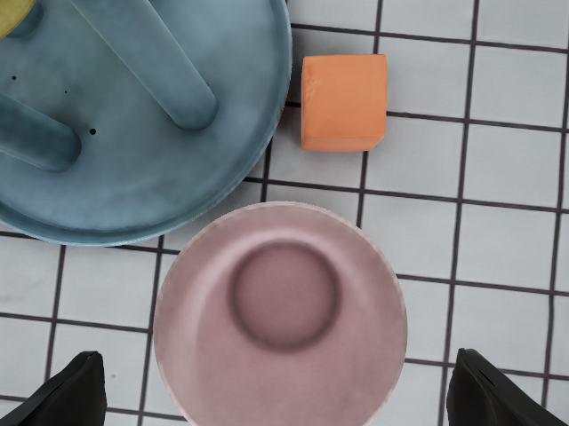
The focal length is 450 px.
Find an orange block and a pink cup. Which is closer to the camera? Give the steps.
Orange block: at (359, 85), depth ≈ 18.4 cm
Pink cup: at (316, 290), depth ≈ 21.1 cm
Compare the depths: 18.4 < 21.1
Answer: orange block
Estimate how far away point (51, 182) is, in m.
0.217
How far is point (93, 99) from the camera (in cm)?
21.8
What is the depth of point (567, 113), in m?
0.217
